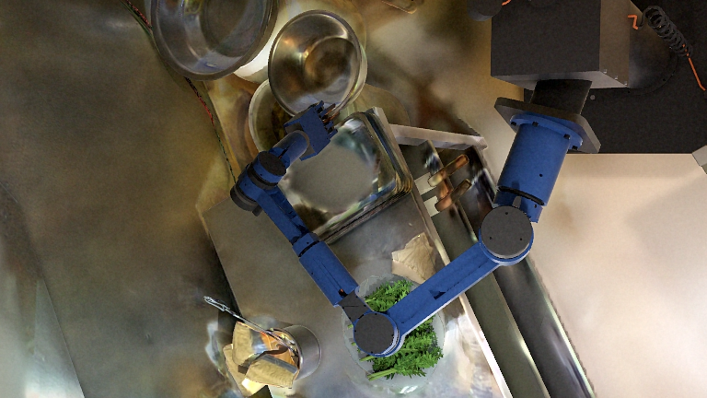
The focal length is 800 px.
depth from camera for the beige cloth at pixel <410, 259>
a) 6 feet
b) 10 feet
a) 6 feet
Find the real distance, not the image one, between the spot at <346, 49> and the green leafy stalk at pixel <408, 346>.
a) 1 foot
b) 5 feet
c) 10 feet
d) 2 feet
d) 2 feet
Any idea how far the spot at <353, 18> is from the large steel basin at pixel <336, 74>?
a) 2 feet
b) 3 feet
b) 3 feet
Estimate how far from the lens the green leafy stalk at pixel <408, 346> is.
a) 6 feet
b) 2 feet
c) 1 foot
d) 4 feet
a) 6 feet
